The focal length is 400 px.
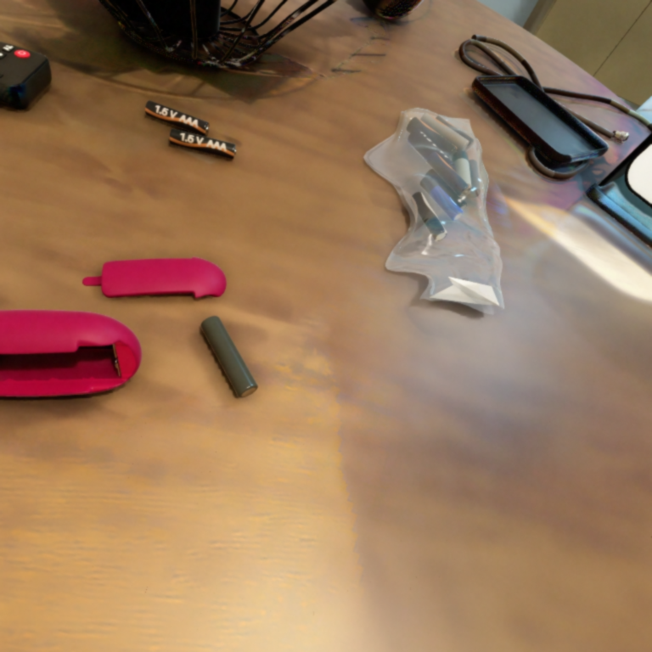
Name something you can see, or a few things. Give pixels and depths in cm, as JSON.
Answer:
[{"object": "lettered battery", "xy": [206, 145], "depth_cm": 27.5}, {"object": "dark grey battery", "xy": [210, 325], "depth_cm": 19.7}, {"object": "pink battery cover", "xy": [198, 283], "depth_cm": 21.2}, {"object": "black wire basket", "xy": [310, 2], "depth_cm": 27.7}, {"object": "black shallow rectangular tray", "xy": [560, 133], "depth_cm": 45.5}, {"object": "looped cable", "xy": [468, 62], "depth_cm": 51.3}]

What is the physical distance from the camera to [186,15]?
1.099ft

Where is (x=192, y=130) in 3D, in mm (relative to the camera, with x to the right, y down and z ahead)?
(-96, -140, 286)

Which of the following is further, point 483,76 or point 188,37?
point 483,76

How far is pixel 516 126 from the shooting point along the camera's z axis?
0.426 metres

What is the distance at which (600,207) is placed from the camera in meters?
0.399

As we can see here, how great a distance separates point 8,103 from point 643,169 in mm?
506

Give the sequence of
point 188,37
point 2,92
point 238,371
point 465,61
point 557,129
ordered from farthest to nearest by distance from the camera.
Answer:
point 465,61 > point 557,129 > point 188,37 > point 2,92 > point 238,371

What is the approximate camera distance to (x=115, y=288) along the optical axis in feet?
0.656

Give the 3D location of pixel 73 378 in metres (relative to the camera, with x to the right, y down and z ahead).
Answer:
(-0.106, 0.022, 0.166)

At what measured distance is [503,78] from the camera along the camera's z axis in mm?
484

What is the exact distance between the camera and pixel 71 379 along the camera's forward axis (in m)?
0.166

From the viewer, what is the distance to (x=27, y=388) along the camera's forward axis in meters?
0.159

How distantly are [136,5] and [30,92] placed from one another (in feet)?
0.455

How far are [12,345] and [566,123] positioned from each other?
577mm

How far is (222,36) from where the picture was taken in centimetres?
37.1

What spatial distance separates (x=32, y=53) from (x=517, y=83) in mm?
513

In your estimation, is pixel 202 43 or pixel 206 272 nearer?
pixel 206 272
